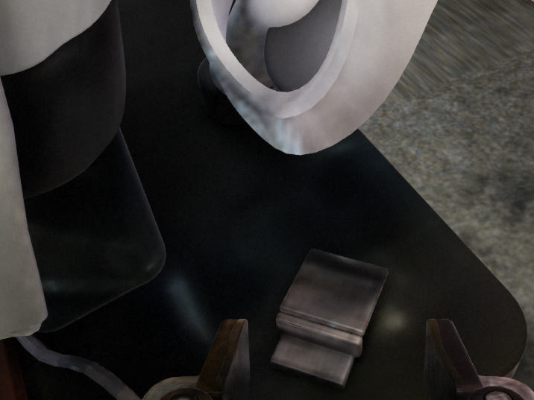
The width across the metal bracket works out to 32 millimetres.
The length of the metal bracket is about 49 millimetres.
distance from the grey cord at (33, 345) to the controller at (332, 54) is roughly 150 millimetres
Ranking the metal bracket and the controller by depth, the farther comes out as the metal bracket.
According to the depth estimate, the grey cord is 209 millimetres from the camera.
